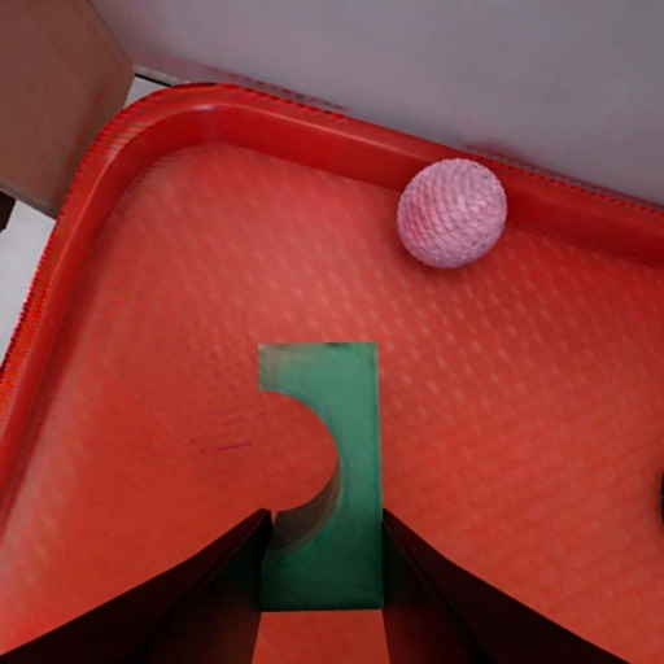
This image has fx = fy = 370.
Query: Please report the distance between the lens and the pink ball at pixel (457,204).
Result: ~127 millimetres.
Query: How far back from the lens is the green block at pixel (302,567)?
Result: ~82 millimetres.
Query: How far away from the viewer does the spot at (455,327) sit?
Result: ~162 millimetres.
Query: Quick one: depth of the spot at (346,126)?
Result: ~152 millimetres.
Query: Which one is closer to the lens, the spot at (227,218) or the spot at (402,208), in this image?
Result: The spot at (402,208).
